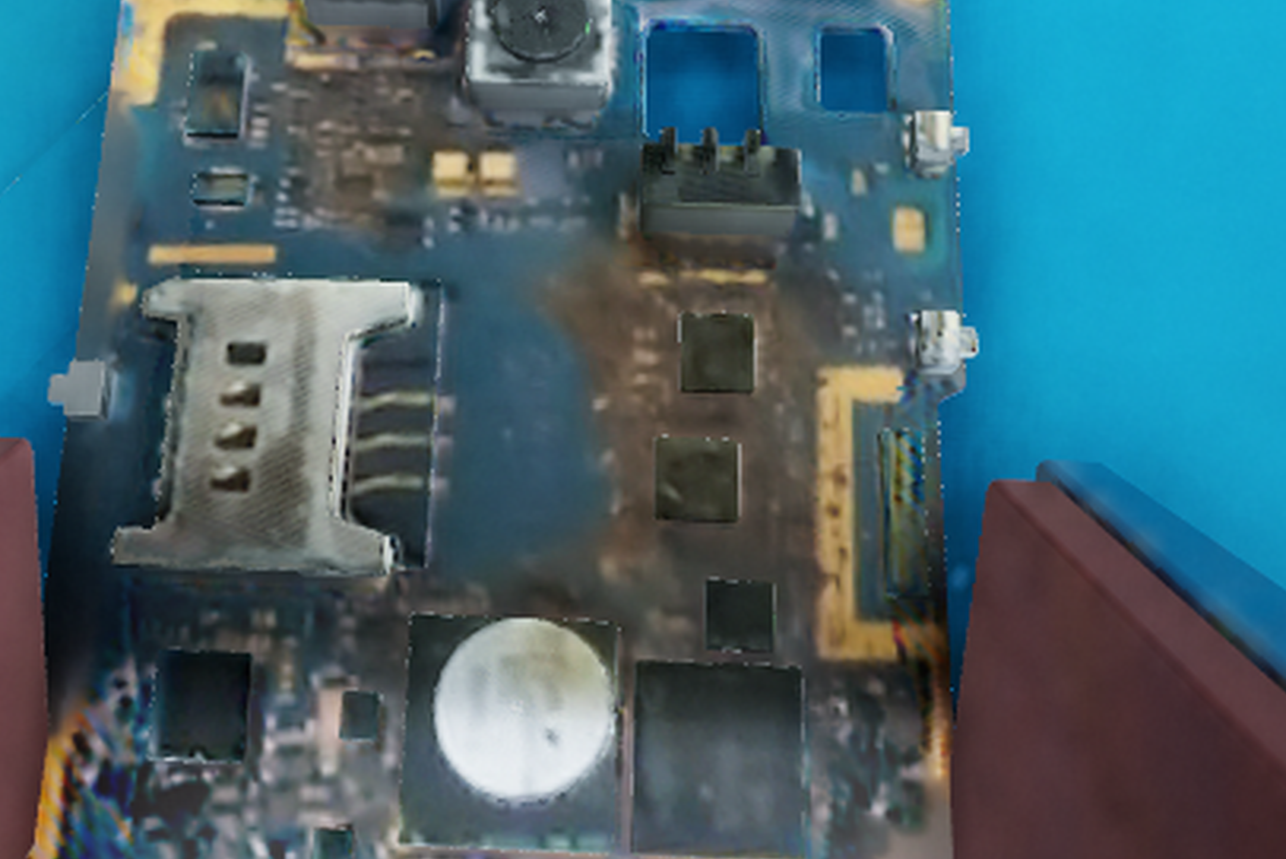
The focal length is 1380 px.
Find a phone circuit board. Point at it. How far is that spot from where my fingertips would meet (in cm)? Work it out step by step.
Where the fingertips would meet: pixel (498, 651), depth ~ 7.7 cm
Phone circuit board: pixel (612, 743), depth ~ 7.8 cm
Forward = object depth - fingertip depth = 7.8 - 7.7 = 0.1 cm
Right of the fingertips ~ 0.6 cm
Down from the fingertips ~ 0.5 cm
Straight-line distance = sqrt(forward**2 + right**2 + down**2) = sqrt(0.1**2 + 0.6**2 + 0.5**2) = 0.8 cm
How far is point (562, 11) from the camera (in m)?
0.087
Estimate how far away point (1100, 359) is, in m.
0.094
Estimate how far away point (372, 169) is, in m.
0.089
